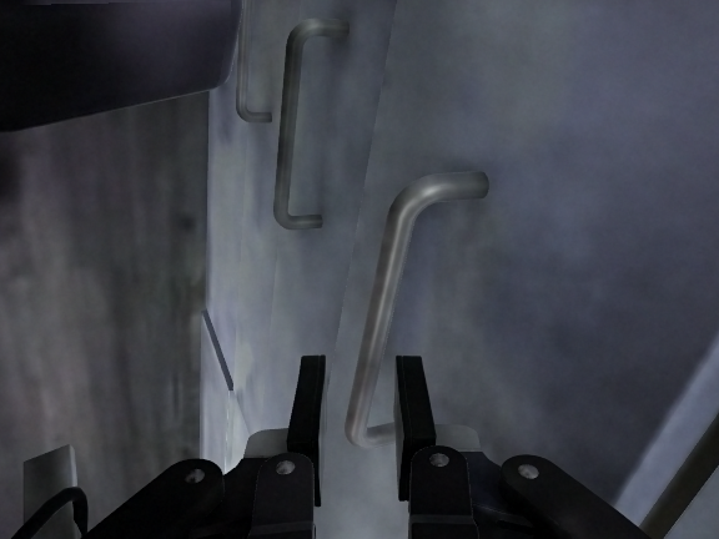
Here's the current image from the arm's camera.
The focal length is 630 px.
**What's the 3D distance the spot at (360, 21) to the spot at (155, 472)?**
1.003 meters

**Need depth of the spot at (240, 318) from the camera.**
0.600 meters

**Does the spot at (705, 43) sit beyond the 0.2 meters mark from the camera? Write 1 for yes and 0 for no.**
0

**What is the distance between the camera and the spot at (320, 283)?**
0.350 meters

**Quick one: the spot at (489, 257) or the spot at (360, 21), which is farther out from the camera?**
the spot at (360, 21)

